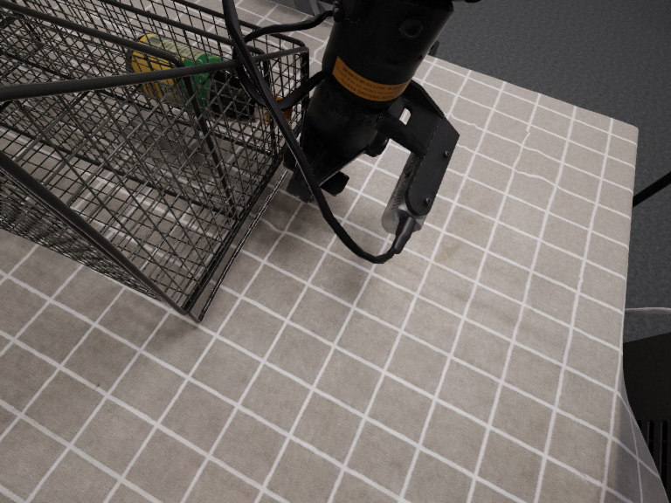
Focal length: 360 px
Question: Of the black wire rack seen at (104, 82) and point (580, 472), which lies nearer to the camera? Return JSON.
Answer: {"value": "black wire rack seen at (104, 82)"}

Question: i need the depth for point (36, 377)
In inches, please. Return JSON.
Answer: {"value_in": 11.1}

Question: In this picture, how far from the camera is point (578, 199)? In inches, please. Return JSON.
Answer: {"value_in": 15.7}

Question: Estimate how far from the lens point (440, 358) is. In inches, please. Return JSON.
Answer: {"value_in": 12.3}

Question: Next, the distance between the black wire rack seen at (104, 82) and point (617, 184). In inches, please. Return JSON.
Answer: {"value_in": 19.6}

Question: Is point (617, 184) or is point (114, 493) the farther one from the camera? Return JSON.
Answer: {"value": "point (617, 184)"}

Question: I'd like the distance from the camera to point (397, 217). In inches, please. Return JSON.
Answer: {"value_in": 9.7}

